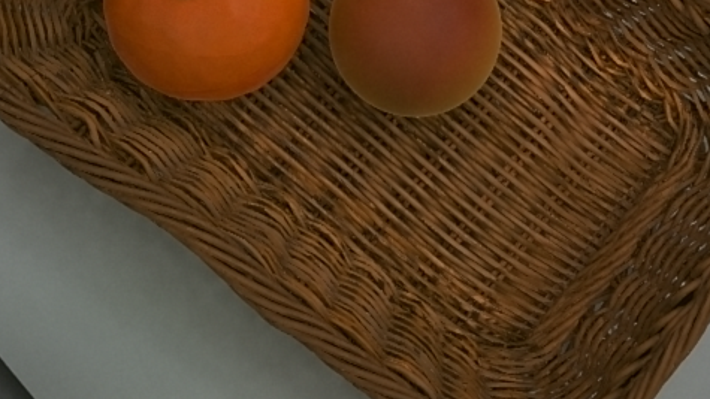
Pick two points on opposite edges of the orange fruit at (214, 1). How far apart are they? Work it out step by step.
True size ≈ 7.2 cm
Edge pixels: (103, 1), (309, 1)
Apparent size = 309 - 103 = 206 px
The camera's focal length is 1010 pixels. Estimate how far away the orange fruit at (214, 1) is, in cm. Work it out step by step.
Distance from the camera = focal length × true size / apparent size = 1010 × 7.2 / 206 = 35.3 cm
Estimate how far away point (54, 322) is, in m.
0.412
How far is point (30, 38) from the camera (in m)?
0.379
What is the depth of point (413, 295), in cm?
40.5
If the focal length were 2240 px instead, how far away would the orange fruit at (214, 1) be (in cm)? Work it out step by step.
Distance from the camera = focal length × true size / apparent size = 2240 × 7.2 / 206 = 78.3 cm
